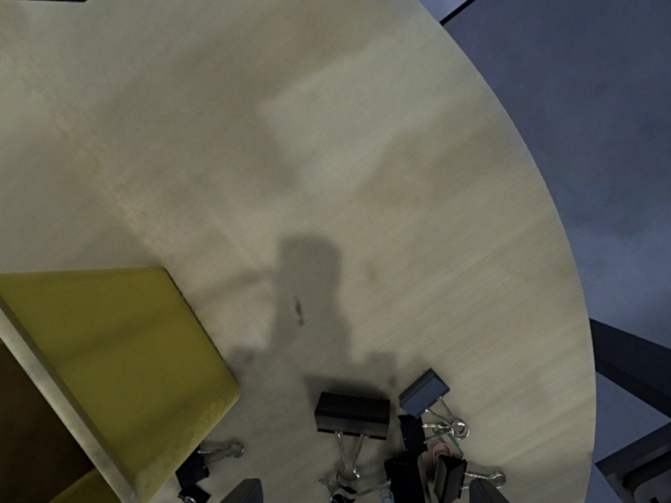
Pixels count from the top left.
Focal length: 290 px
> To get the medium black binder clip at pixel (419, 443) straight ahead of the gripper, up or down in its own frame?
down
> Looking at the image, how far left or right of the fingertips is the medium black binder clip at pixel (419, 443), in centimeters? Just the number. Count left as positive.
-3.6
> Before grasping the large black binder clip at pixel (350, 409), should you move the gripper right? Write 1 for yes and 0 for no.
0
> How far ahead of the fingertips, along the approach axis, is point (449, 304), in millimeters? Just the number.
119
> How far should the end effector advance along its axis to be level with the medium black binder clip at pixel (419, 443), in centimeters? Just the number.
9.9
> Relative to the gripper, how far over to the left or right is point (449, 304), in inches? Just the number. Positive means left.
-2.2
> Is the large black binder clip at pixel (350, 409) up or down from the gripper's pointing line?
down
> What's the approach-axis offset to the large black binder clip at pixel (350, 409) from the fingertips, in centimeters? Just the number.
10.0
